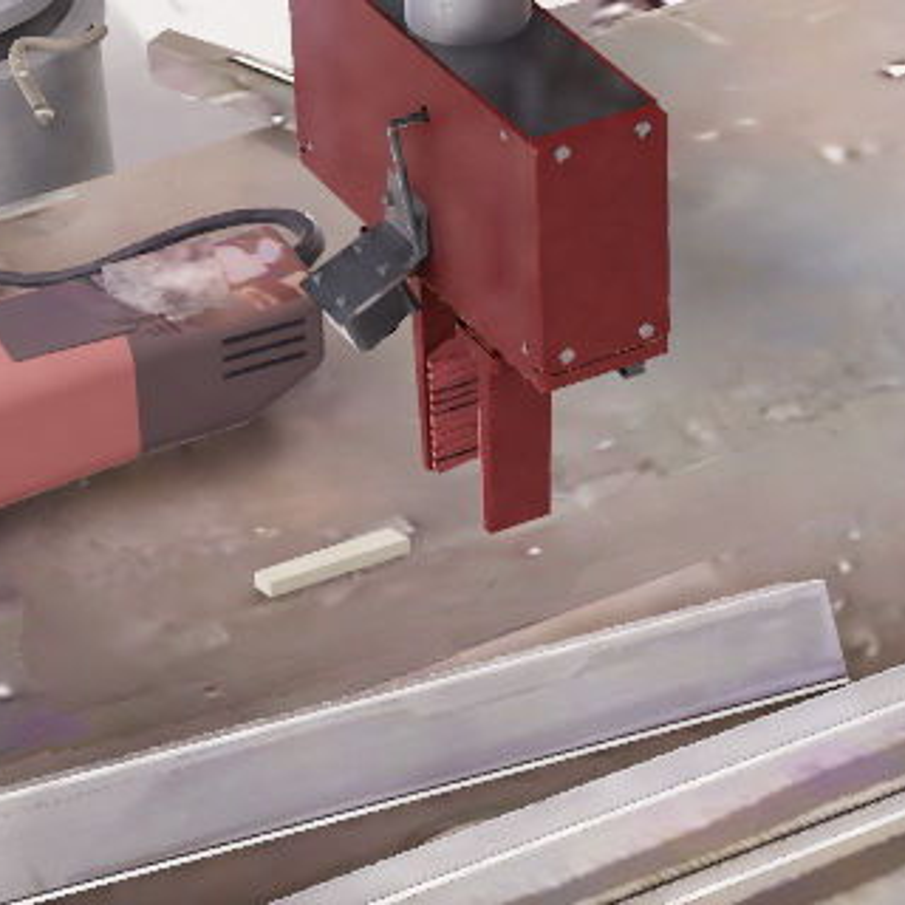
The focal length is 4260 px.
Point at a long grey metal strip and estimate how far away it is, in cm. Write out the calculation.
Location: (275, 779)
Edges: (291, 710), (321, 825)
Apparent size = sqrt((321 - 291)**2 + (825 - 710)**2) = 119 px
Actual size ~ 3.9 cm
Distance from the camera = focal length * actual size / apparent size = 4260 * 3.9 / 119 = 139.6 cm
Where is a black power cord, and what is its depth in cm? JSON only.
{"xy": [315, 238], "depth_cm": 149.1}
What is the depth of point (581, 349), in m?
1.246
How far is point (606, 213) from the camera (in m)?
1.225
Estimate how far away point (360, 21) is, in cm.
128.6
